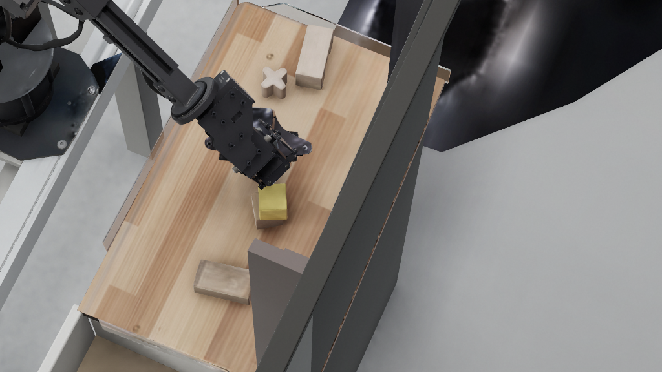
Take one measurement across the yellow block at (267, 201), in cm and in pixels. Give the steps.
True size ≈ 2.8 cm
Edges: (258, 202), (286, 201)
Apparent size = √((286 - 258)² + (202 - 201)²) = 28 px
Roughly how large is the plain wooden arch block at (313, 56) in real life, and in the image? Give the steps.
True size ≈ 6.7 cm
Edges: (307, 87), (321, 26)
Apparent size = √((321 - 307)² + (87 - 26)²) = 63 px
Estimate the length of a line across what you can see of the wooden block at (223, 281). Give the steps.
True size ≈ 3.4 cm
Edges: (220, 298), (228, 265)
Apparent size = √((228 - 220)² + (298 - 265)²) = 34 px
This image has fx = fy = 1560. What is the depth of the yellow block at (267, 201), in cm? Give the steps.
Distance from the camera = focal length × true size / apparent size = 1560 × 2.8 / 28 = 156.0 cm
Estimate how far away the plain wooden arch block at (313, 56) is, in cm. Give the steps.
Distance from the camera = focal length × true size / apparent size = 1560 × 6.7 / 63 = 165.9 cm
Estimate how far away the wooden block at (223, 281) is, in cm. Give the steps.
Distance from the camera = focal length × true size / apparent size = 1560 × 3.4 / 34 = 156.0 cm
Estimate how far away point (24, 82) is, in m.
1.519
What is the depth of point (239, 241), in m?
1.581
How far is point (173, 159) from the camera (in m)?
1.613
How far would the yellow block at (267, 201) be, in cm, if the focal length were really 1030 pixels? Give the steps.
Distance from the camera = focal length × true size / apparent size = 1030 × 2.8 / 28 = 103.0 cm
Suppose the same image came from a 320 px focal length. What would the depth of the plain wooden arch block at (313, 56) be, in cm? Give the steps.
Distance from the camera = focal length × true size / apparent size = 320 × 6.7 / 63 = 34.0 cm
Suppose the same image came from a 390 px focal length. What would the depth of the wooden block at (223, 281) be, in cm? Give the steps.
Distance from the camera = focal length × true size / apparent size = 390 × 3.4 / 34 = 39.0 cm
